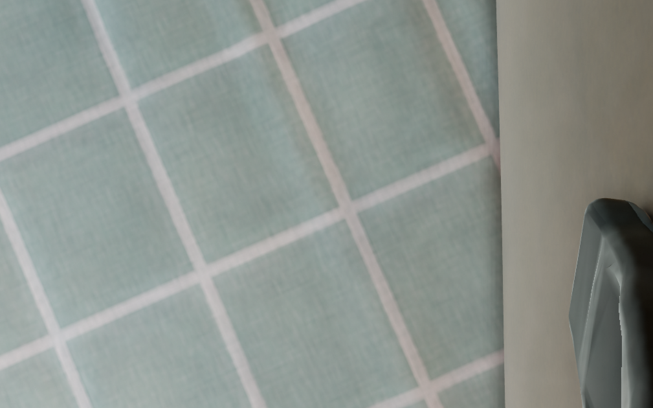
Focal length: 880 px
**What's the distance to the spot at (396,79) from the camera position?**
21.6 centimeters

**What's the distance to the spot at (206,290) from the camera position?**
21.6 centimeters

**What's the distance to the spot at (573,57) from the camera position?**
14.7 centimeters

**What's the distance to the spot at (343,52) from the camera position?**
21.6 centimeters

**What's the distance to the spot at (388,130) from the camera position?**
21.6 centimeters

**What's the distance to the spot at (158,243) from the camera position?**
21.6 centimeters

